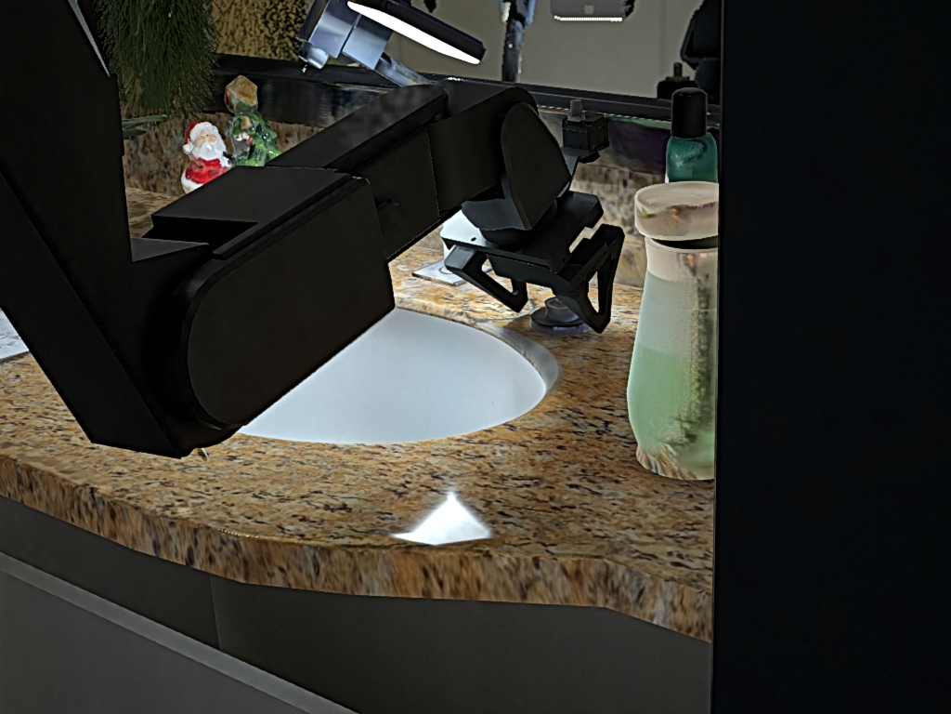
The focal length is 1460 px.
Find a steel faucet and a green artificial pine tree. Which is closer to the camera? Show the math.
Steel faucet: pixel (337, 20), depth: about 107.8 cm
Green artificial pine tree: pixel (174, 52), depth: about 126.5 cm
Comparison: 107.8 < 126.5
Closer to the camera: steel faucet
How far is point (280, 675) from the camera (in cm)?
165.0
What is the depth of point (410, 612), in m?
1.474
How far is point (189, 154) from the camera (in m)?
1.249
